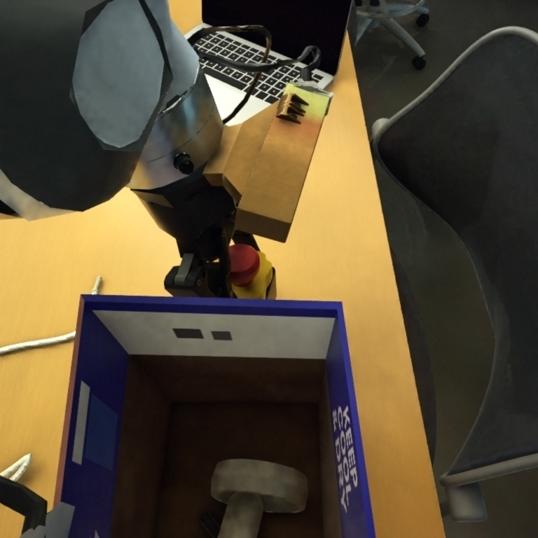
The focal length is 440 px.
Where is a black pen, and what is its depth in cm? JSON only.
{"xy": [211, 527], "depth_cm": 39.7}
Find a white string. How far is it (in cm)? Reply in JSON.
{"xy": [41, 343], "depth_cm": 50.5}
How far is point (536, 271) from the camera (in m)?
0.440
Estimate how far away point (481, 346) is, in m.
1.522
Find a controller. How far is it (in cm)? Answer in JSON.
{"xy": [280, 494], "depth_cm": 34.8}
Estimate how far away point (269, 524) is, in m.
0.405
